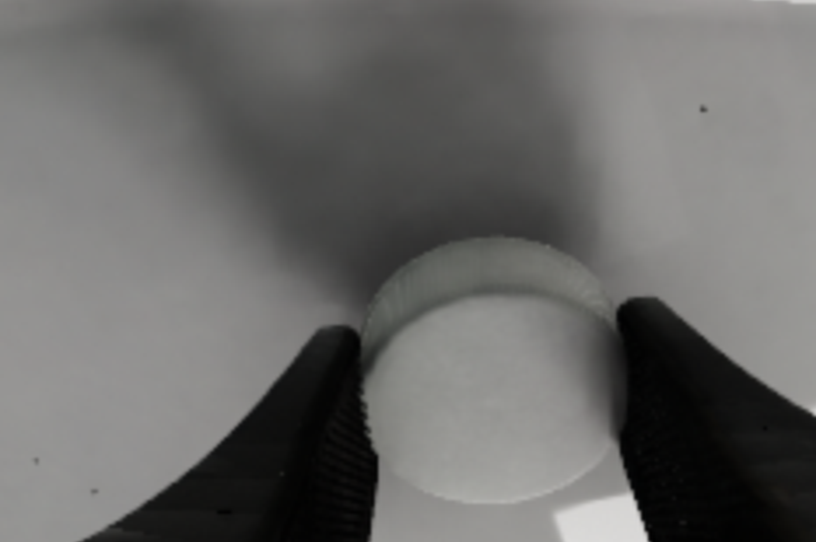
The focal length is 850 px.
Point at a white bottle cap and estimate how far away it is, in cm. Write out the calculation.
Pixel: (548, 389)
Endpoints: (357, 370), (626, 370)
Apparent size = 626 - 357 = 269 px
True size ≈ 3.7 cm
Depth = focal length × true size / apparent size = 850 × 3.7 / 269 = 11.7 cm
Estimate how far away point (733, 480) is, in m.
0.07
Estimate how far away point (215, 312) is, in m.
0.14
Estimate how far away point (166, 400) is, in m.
0.15
